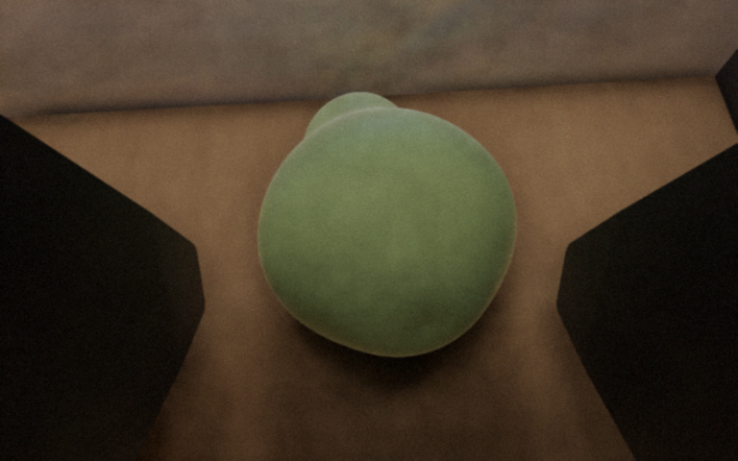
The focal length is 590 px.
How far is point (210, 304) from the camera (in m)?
0.112
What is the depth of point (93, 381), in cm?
5.8
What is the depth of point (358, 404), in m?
0.103
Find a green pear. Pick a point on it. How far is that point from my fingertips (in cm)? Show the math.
Where the fingertips would meet: pixel (381, 273), depth ≈ 9.1 cm
Green pear: pixel (400, 200), depth ≈ 7.7 cm
Forward = object depth - fingertip depth = 7.7 - 9.1 = -1.4 cm
Right of the fingertips ≈ 0.2 cm
Down from the fingertips ≈ -1.1 cm
Straight-line distance = sqrt(forward^2 + right^2 + down^2) = sqrt((-1.4)^2 + 0.2^2 + (-1.1)^2) = 1.8 cm
